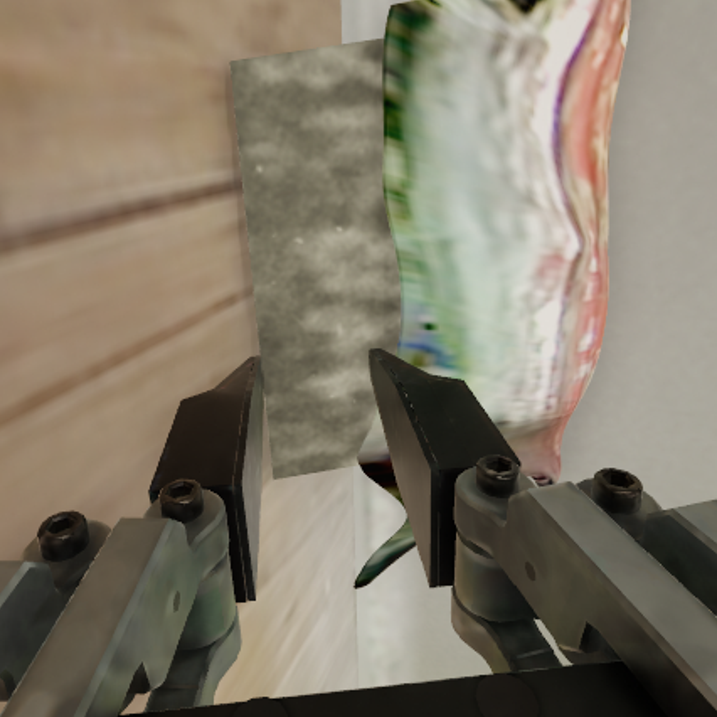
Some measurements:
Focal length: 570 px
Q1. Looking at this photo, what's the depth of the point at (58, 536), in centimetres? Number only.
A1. 6.1

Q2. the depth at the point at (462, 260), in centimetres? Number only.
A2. 13.5

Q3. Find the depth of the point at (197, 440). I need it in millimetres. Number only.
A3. 87

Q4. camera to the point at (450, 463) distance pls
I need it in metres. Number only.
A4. 0.081

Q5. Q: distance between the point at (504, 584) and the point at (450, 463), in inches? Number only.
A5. 0.6

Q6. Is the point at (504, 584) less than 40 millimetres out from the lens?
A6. no

